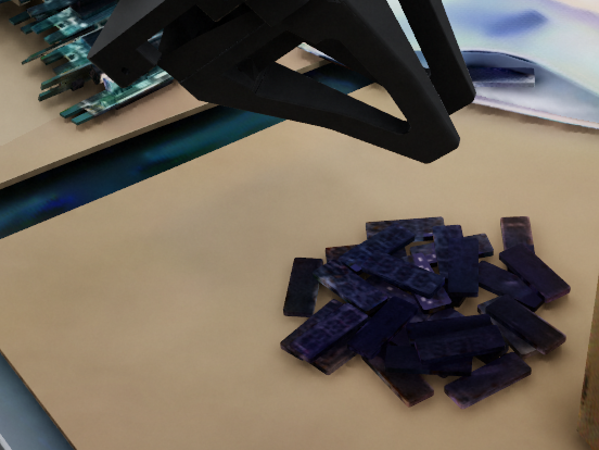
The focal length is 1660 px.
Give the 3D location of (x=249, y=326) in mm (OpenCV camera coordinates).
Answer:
(-17, 34, 556)

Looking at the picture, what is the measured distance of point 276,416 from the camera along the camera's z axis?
0.523 m

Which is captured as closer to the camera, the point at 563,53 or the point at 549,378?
the point at 549,378

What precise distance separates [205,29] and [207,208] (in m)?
0.142

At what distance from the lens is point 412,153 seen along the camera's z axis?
0.499 meters

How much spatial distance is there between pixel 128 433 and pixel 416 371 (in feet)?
0.307

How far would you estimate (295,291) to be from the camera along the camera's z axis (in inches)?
22.21

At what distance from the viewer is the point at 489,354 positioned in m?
0.536

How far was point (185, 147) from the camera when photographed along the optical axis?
63.9 cm

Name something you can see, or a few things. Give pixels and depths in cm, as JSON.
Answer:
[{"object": "dark rectangular module", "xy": [410, 361], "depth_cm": 53.2}]

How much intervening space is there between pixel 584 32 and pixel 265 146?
133 millimetres

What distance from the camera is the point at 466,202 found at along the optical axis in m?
0.600

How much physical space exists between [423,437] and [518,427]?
0.029 metres

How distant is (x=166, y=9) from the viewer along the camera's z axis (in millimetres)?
436

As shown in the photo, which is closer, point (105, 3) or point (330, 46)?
point (330, 46)

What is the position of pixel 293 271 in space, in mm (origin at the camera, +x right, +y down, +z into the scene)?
(-2, 16, 572)

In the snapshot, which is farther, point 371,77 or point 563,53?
point 563,53

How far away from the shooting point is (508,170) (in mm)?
613
